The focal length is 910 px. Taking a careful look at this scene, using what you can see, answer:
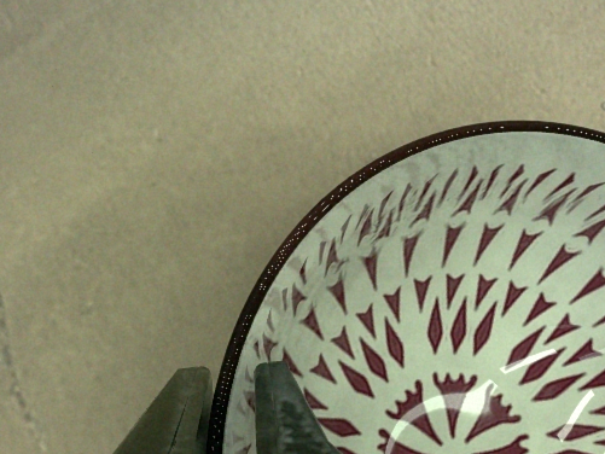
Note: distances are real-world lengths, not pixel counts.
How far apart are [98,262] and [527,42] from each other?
13.3 centimetres

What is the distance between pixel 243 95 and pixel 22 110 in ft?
0.18

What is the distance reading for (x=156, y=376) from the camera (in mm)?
212

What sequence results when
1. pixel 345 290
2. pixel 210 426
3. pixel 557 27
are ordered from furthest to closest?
1. pixel 557 27
2. pixel 345 290
3. pixel 210 426

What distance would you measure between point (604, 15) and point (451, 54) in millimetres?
51

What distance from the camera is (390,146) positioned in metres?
0.24

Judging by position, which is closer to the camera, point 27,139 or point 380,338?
point 380,338

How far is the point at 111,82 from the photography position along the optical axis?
225 mm

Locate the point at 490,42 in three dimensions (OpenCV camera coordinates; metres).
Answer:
(0.052, -0.051, 0.253)

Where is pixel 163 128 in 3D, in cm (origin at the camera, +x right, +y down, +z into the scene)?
(-3.4, -2.4, 22.6)

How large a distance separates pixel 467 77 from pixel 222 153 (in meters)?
0.07

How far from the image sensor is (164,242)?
0.22m

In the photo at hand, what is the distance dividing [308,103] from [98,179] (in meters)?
0.06

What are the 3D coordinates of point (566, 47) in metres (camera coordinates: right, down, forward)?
(0.075, -0.051, 0.258)

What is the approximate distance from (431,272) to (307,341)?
0.03 m

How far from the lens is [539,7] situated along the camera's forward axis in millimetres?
259

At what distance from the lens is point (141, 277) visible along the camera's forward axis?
0.22 metres

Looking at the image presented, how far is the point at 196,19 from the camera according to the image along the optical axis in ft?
0.77

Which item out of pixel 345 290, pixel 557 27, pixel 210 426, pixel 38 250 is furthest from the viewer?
pixel 557 27

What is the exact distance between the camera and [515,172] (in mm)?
167

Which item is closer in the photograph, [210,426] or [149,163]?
[210,426]

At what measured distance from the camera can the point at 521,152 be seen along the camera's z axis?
161 millimetres

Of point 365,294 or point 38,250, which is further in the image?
point 38,250
